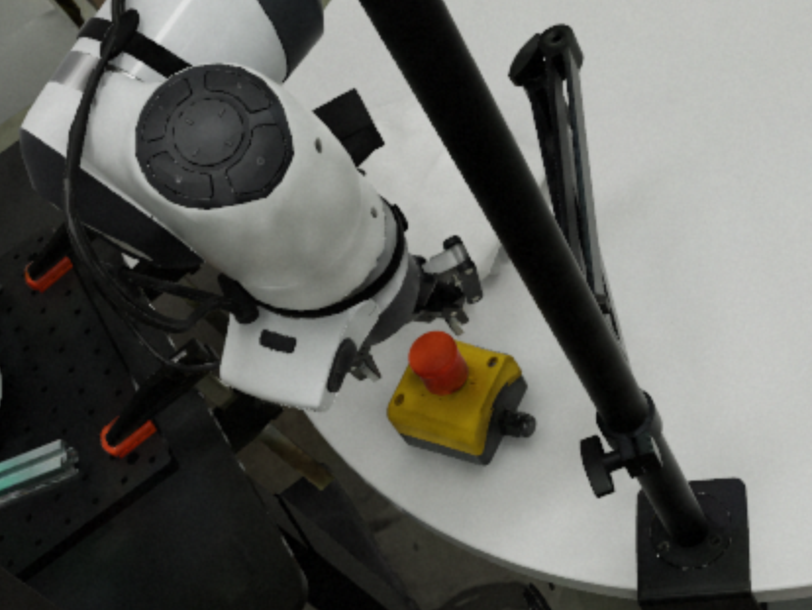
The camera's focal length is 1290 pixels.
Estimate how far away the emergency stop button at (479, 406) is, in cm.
96.5
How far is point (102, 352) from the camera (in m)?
1.035
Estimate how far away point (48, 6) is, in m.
1.763
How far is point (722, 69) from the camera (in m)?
1.121
